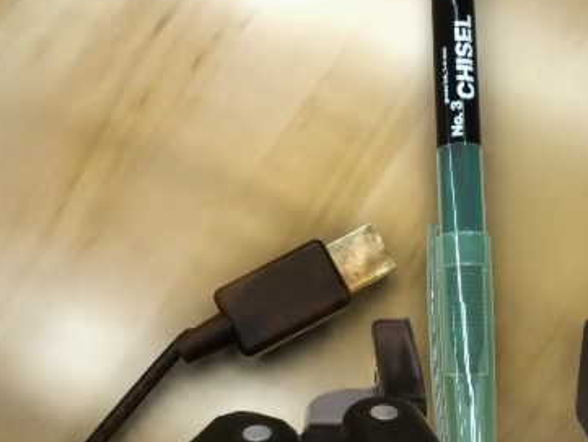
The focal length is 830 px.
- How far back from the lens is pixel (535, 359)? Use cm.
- 18.7 cm
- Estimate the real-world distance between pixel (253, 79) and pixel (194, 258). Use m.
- 0.047 m
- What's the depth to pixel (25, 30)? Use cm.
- 21.1 cm
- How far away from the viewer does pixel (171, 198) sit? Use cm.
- 19.9 cm
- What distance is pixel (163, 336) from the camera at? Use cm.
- 19.1 cm
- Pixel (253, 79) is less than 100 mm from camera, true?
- No
